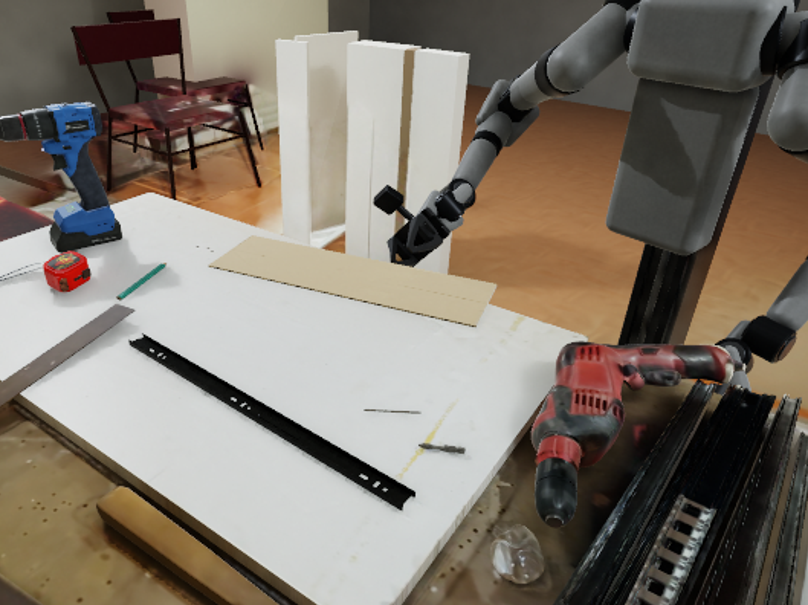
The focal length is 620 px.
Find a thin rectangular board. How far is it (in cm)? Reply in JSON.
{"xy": [422, 295], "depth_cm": 94.5}
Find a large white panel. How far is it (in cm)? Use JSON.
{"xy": [393, 368], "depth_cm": 78.6}
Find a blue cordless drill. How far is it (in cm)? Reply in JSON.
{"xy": [63, 133], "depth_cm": 100.1}
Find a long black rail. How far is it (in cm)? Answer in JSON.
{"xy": [726, 595], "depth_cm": 49.1}
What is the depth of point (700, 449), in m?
0.631
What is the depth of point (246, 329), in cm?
86.3
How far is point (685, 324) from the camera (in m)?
1.300
